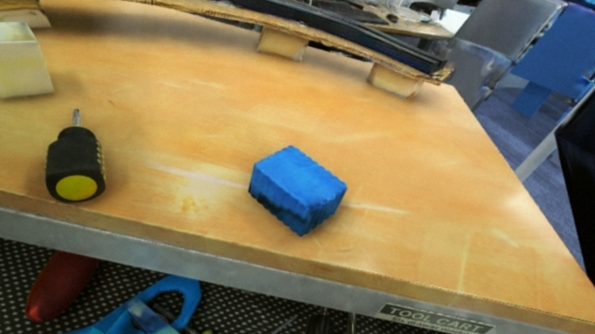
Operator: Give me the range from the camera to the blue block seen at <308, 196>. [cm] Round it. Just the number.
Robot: 22
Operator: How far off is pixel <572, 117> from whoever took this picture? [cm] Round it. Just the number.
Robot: 64
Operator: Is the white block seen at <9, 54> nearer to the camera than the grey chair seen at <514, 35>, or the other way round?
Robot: white block
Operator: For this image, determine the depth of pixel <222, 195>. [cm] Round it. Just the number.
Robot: 24
